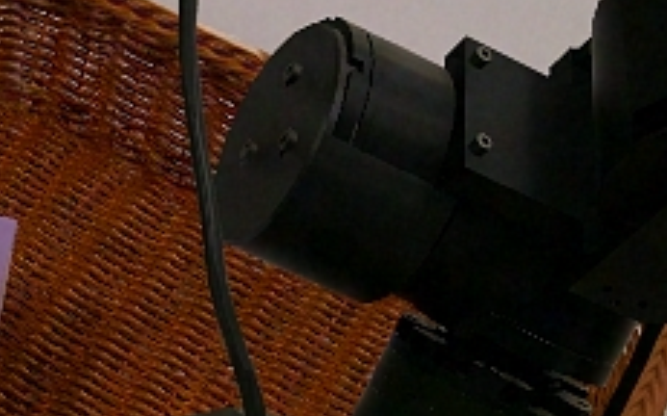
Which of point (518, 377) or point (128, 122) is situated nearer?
point (518, 377)

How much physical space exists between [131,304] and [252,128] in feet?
1.151

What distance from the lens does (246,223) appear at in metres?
0.640

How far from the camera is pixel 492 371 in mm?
661

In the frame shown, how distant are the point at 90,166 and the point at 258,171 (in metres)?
0.403

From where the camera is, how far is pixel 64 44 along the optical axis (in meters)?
1.035

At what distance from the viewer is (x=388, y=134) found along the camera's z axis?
62.8 cm

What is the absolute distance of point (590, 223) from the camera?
0.638 metres

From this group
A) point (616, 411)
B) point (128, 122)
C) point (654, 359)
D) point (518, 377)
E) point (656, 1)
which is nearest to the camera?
point (656, 1)

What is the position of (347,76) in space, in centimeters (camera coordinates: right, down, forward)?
(0.4, -3.2, 62.8)

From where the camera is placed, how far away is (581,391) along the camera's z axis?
0.692 m

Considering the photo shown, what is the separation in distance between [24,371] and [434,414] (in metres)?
0.344

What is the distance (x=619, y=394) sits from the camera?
28.03 inches

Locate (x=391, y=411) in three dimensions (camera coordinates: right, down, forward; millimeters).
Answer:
(15, 53, 666)

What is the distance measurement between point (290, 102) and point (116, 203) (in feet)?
1.295

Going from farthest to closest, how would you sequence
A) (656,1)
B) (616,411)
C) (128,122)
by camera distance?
1. (128,122)
2. (616,411)
3. (656,1)

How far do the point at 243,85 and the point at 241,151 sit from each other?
0.364m

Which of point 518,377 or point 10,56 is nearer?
point 518,377

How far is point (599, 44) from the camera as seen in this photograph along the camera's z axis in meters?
0.643

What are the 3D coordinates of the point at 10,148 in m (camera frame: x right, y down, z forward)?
(-0.133, -0.024, 1.039)

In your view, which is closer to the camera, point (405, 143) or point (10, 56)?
point (405, 143)

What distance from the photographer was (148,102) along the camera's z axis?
3.397 feet

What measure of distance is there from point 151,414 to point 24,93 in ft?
0.519
